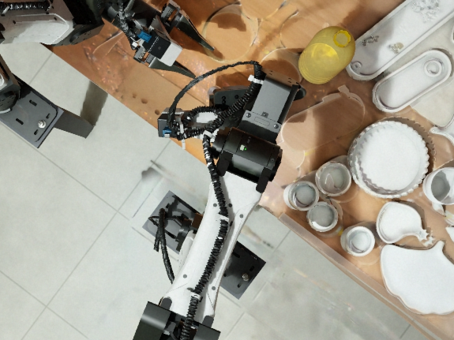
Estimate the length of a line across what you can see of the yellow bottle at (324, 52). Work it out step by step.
True size: about 6.6 cm
Edge pixels: (311, 39), (342, 70)
Size in the image = sqrt((342 - 311)^2 + (70 - 39)^2) = 44 px
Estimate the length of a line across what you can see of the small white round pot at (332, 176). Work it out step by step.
True size: about 5.9 cm
Edge pixels: (325, 163), (341, 194)
Size in the image = sqrt((341 - 325)^2 + (194 - 163)^2) = 35 px
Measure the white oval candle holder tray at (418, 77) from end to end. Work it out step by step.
True size: about 14.8 cm
Edge pixels: (374, 104), (449, 58)
Size in the image = sqrt((449 - 374)^2 + (104 - 58)^2) = 88 px
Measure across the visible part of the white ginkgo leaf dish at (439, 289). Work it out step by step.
True size: about 11.0 cm
Edge pixels: (427, 248), (432, 313)
Size in the image = sqrt((432 - 427)^2 + (313 - 248)^2) = 65 px
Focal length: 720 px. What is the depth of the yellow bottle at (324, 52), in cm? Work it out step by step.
Depth = focal length * true size / size in the image = 720 * 6.6 / 44 = 108.0 cm
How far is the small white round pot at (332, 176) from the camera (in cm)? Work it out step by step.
Depth = focal length * true size / size in the image = 720 * 5.9 / 35 = 121.4 cm
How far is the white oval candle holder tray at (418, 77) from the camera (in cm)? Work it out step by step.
Depth = focal length * true size / size in the image = 720 * 14.8 / 88 = 121.1 cm
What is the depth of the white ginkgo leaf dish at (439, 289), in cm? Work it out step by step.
Depth = focal length * true size / size in the image = 720 * 11.0 / 65 = 121.8 cm
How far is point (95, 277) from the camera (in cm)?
207.0
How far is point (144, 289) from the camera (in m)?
2.06
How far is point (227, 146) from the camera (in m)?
0.87
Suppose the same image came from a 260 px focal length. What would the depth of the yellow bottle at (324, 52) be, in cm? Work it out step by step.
Depth = focal length * true size / size in the image = 260 * 6.6 / 44 = 39.0 cm
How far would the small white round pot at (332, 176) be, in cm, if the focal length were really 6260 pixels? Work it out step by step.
Depth = focal length * true size / size in the image = 6260 * 5.9 / 35 = 1055.3 cm
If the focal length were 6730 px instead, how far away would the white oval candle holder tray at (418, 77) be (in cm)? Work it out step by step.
Depth = focal length * true size / size in the image = 6730 * 14.8 / 88 = 1131.9 cm
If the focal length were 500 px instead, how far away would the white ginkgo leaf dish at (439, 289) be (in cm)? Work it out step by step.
Depth = focal length * true size / size in the image = 500 * 11.0 / 65 = 84.6 cm
